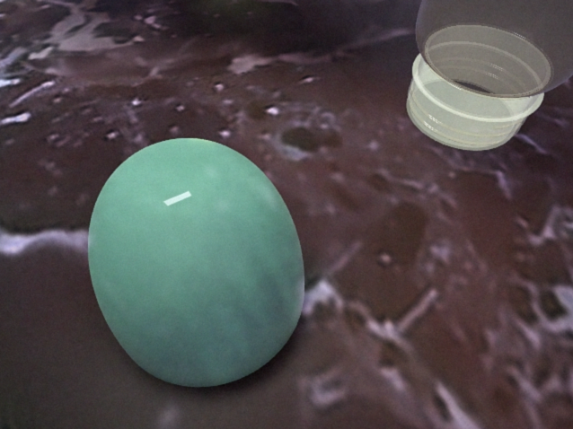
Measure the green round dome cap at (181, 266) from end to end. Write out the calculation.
Real span ≈ 4.9 cm
Edge pixels: (95, 295), (295, 228)
Span in the image = √((295 − 95)² + (295 − 228)²) = 211 px
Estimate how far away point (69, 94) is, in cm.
18.1
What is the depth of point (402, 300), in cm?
12.7
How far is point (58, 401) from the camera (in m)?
0.108
